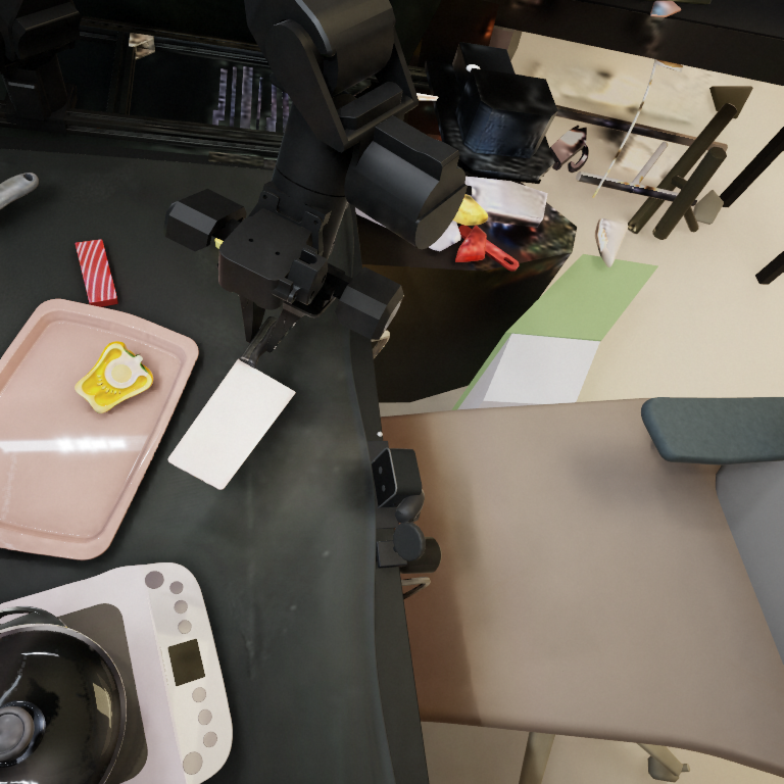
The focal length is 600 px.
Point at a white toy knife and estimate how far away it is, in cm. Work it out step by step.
Location: (240, 413)
Edges: (218, 386), (271, 424)
Apparent span = √((271 − 218)² + (424 − 386)²) = 65 px
Physical span ≈ 5.3 cm
Depth = focal length × physical span / apparent span = 600 × 5.3 / 65 = 48.9 cm
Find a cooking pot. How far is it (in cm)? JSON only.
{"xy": [51, 621], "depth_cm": 37.3}
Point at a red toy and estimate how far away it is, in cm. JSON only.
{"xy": [466, 253], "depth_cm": 104.1}
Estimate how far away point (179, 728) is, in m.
0.40
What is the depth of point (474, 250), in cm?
104.5
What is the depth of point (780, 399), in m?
0.84
